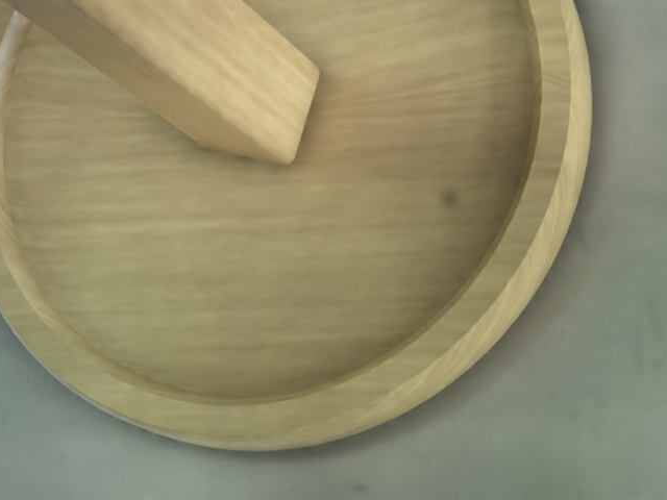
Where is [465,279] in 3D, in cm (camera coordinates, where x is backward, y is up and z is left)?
(-54.2, -0.5, -2.4)

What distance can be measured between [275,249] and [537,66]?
2.39 inches

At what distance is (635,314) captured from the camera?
0.540m

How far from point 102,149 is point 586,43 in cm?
9.7

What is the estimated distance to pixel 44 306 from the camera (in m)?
0.567

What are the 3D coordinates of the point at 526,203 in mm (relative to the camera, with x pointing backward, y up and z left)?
(-538, 8, -35)

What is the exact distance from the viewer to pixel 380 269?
549mm

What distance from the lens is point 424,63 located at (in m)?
0.556

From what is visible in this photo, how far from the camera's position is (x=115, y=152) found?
57.3 centimetres

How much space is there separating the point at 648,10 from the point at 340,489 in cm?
10.7

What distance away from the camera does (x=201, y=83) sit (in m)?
0.515

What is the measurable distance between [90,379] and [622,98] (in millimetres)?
114

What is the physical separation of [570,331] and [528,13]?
2.36 inches

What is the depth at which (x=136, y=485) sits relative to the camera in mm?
565

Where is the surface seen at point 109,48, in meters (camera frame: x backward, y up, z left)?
(-0.496, 0.034, 0.038)

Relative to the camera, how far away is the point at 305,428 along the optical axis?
54.3 cm

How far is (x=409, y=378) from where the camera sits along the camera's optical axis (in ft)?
1.763

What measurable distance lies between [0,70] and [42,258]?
4.0 cm
